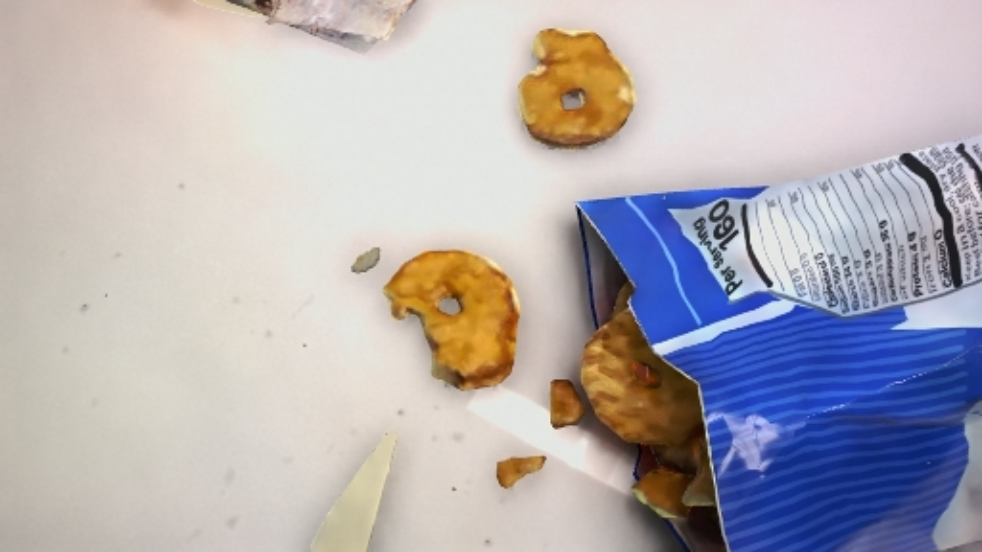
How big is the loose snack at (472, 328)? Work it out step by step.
Real span: about 4.4 cm
Opposite edges: (420, 253), (506, 377)
Span in the image = sqrt((506 - 420)^2 + (377 - 253)^2) = 151 px
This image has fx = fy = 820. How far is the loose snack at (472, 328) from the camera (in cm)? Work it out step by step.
Depth = focal length * real span / span in the image = 820 * 4.4 / 151 = 23.9 cm
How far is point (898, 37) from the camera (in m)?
0.28
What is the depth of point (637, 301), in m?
0.20
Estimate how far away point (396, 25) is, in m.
0.26
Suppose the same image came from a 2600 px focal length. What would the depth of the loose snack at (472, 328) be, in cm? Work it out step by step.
Depth = focal length * real span / span in the image = 2600 * 4.4 / 151 = 75.8 cm
